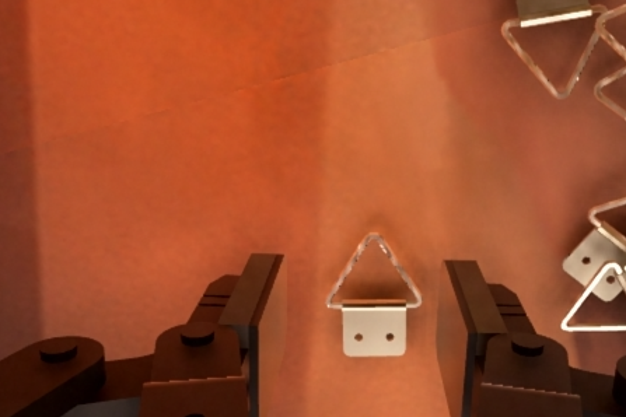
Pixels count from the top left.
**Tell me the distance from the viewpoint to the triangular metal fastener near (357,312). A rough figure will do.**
Roughly 0.17 m.

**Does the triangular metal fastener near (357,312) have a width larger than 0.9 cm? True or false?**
True.

